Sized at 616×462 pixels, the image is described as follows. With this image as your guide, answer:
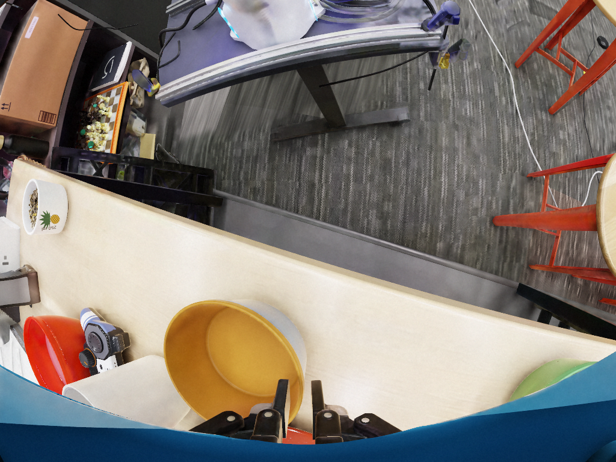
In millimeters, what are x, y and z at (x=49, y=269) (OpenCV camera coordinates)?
(-436, 65, 344)

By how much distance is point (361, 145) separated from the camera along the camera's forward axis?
1.180 m

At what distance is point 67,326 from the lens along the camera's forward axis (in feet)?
0.895

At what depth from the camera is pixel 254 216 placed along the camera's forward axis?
131.4 centimetres

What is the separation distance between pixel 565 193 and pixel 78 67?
2493 mm

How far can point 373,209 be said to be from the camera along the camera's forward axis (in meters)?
1.172

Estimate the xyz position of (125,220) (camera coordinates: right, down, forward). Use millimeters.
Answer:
(-210, -12, 286)

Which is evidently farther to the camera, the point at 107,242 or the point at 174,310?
the point at 107,242

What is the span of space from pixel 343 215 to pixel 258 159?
479mm

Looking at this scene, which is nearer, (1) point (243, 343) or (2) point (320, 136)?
(1) point (243, 343)

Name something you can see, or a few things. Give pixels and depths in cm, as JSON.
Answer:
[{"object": "stool", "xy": [605, 228], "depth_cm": 39.1}, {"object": "small white bowl", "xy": [55, 219], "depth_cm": 30.0}]

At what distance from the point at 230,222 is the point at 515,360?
4.244ft

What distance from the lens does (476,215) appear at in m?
1.055

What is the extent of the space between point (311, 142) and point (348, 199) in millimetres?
305

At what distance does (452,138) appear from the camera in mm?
1075

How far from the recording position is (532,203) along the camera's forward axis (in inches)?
38.56

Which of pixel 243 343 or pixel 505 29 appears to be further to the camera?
pixel 505 29

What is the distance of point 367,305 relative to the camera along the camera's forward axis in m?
0.221
